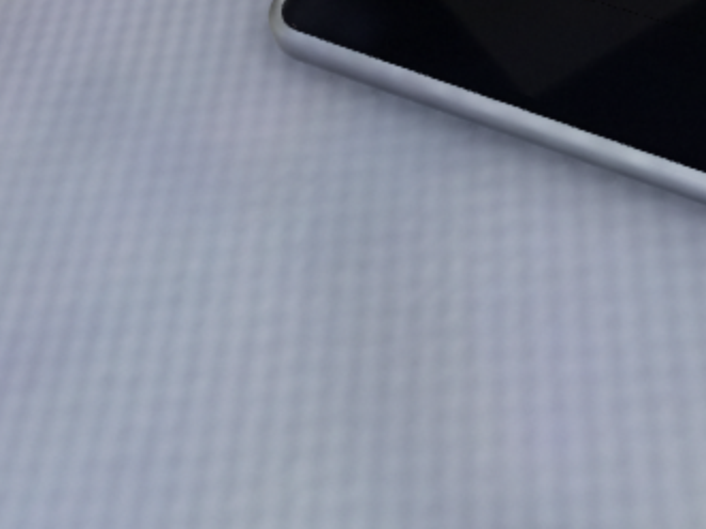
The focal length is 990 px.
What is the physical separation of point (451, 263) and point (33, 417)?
9.6cm

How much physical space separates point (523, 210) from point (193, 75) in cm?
9.6

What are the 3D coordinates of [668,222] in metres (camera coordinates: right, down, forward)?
(0.070, -0.009, 0.215)

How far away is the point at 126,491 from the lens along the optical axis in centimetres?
20.9

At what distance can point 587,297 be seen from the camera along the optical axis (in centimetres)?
21.1

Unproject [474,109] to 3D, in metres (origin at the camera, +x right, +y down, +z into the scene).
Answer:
(0.028, -0.036, 0.228)

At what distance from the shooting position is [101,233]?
24.0cm

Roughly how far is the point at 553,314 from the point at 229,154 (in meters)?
0.089

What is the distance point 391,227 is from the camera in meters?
0.227

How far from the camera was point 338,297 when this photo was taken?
22.1 cm

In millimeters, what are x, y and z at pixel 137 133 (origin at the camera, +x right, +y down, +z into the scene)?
(-55, -33, 253)

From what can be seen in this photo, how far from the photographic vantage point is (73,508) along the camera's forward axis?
209mm

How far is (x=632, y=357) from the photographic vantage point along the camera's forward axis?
0.666 ft

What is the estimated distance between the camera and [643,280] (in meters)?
0.210

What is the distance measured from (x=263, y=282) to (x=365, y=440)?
0.044 metres

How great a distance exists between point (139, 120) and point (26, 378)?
71 millimetres

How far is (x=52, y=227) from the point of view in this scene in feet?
0.798
